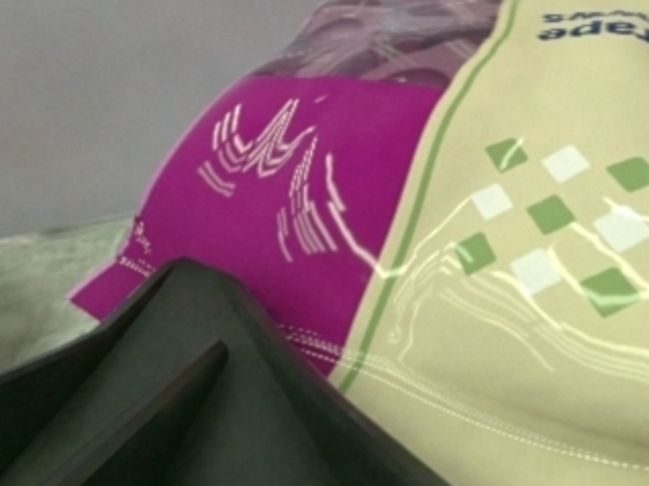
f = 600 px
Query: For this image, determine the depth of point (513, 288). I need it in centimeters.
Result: 9.8
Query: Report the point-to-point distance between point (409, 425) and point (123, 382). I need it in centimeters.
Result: 4.4
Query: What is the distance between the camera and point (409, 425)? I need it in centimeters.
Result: 10.0
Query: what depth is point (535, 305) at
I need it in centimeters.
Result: 9.5
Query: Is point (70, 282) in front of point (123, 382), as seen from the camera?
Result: No.
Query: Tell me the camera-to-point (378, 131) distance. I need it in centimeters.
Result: 11.5
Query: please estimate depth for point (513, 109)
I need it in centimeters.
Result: 11.3
